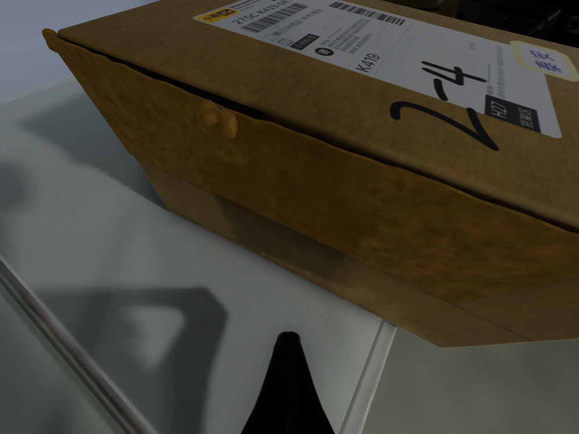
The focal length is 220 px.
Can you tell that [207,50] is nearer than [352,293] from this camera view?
Yes

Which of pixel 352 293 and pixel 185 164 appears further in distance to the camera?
pixel 352 293

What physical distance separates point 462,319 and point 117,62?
153mm

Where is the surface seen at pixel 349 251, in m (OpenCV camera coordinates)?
(0.024, 0.014, 0.087)

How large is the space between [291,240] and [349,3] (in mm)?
127

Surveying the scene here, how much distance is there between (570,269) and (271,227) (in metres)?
0.090

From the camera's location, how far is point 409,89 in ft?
0.224

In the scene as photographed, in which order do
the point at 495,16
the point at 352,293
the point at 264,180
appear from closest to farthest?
the point at 264,180
the point at 352,293
the point at 495,16

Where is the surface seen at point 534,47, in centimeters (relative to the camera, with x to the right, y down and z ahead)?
(11.4, -7.9, 10.2)

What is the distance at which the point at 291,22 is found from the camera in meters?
0.091

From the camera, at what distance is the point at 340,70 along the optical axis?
0.233 feet

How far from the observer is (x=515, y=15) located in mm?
156

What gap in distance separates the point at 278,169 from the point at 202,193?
5.9 centimetres

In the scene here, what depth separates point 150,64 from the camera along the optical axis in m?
0.063

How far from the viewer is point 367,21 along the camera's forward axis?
0.330ft

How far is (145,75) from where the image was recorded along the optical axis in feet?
0.199

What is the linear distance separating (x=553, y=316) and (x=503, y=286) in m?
0.021

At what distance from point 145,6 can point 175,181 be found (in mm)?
72

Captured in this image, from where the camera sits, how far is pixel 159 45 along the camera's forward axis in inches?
2.74

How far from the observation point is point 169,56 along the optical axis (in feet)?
0.217

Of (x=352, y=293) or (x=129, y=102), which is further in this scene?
(x=352, y=293)

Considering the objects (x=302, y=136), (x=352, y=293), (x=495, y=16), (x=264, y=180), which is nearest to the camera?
(x=302, y=136)

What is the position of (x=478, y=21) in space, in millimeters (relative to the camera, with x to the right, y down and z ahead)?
(144, -149, 166)
